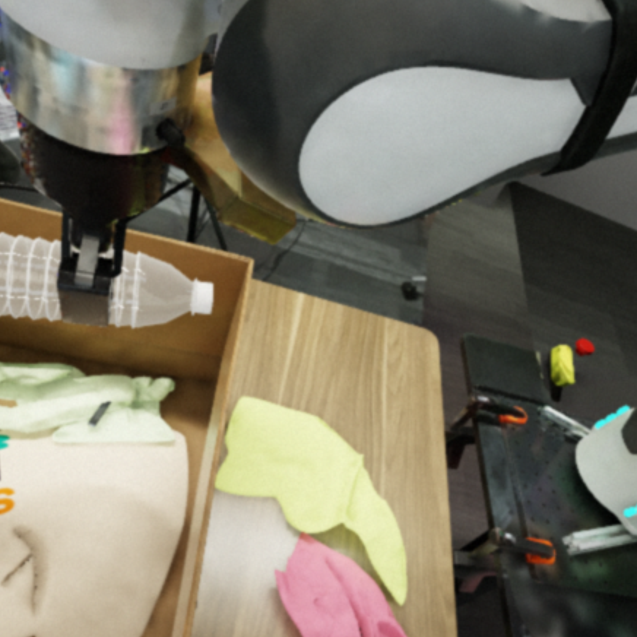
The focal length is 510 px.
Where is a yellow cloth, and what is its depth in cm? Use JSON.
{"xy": [275, 463], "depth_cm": 70.6}
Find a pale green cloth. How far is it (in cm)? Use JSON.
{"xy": [41, 386], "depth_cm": 65.4}
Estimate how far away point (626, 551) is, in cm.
75.6
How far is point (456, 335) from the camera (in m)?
2.08
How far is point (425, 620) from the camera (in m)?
0.66
